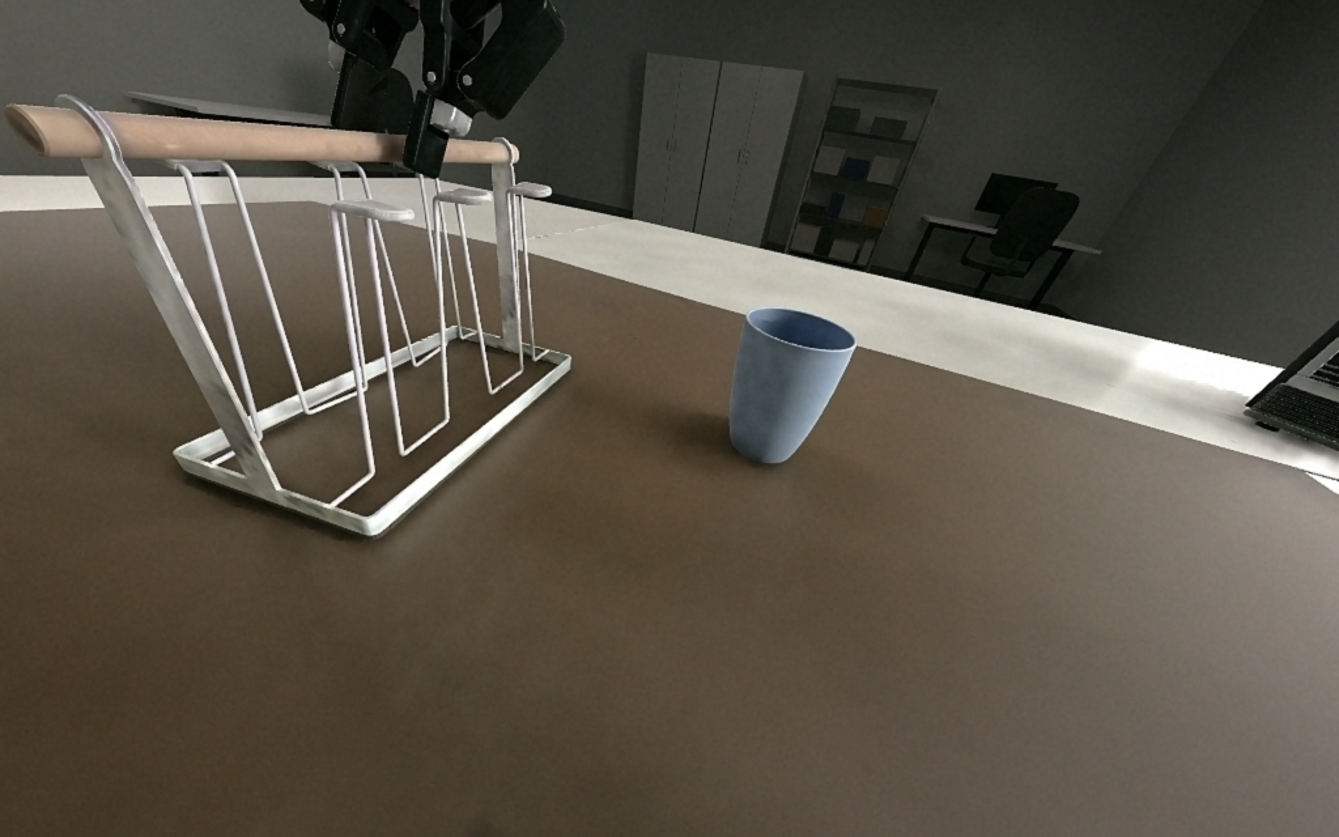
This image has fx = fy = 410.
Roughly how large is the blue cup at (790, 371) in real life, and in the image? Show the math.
True span ≈ 12.1 cm
Opposite edges: (767, 462), (805, 312)
Apparent span = √((805 - 767)² + (462 - 312)²) = 155 px
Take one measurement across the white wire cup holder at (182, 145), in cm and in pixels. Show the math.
True span ≈ 18.6 cm
Opposite edges: (261, 500), (298, 127)
Apparent span = √((298 - 261)² + (500 - 127)²) = 375 px
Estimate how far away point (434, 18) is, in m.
0.19
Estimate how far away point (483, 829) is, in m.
0.14
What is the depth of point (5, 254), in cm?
43.4
